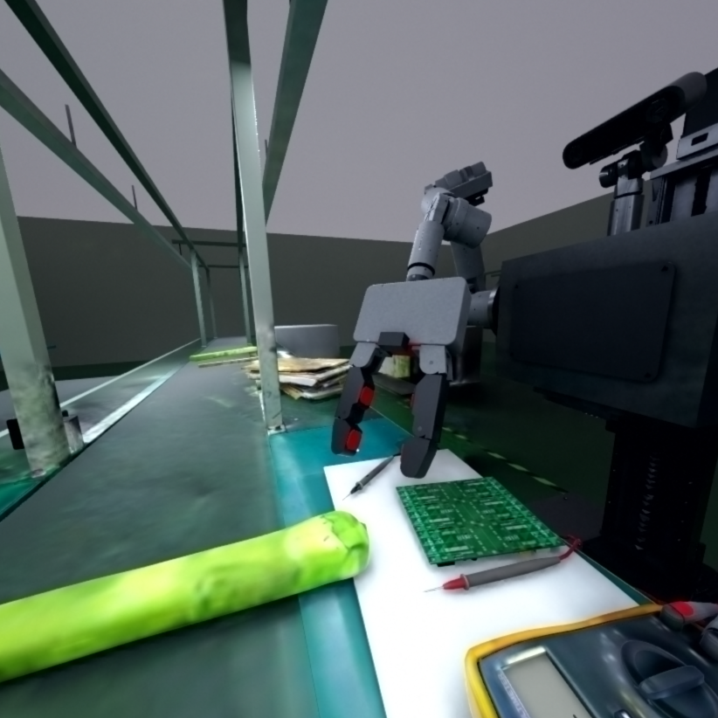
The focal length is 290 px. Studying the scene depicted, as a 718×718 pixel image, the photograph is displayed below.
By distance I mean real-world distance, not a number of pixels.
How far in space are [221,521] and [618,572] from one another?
0.821 meters

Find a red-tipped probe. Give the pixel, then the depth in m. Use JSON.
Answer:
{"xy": [495, 575], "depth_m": 0.263}

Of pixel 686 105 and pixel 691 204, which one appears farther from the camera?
pixel 691 204

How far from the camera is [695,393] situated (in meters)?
0.339

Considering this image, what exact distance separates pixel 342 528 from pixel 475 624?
0.446ft

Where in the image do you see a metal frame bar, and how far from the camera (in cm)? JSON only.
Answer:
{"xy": [243, 81], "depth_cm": 58.3}

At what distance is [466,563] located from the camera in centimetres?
28.7

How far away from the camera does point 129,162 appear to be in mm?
1173

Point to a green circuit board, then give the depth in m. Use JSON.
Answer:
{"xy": [437, 508], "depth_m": 0.352}

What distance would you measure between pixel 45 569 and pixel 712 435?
0.963 meters

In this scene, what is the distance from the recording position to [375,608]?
0.243m

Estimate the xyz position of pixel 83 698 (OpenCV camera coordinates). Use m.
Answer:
(-0.196, 0.243, 0.189)

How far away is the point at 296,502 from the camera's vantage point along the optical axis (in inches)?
15.61

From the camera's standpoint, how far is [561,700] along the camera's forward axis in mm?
154

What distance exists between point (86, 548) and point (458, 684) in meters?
0.410

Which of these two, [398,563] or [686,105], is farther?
[686,105]

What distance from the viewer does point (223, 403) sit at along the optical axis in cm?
89.0

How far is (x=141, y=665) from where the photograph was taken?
208 mm

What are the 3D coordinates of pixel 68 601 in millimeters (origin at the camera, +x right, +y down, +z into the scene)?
(-240, 203, 224)
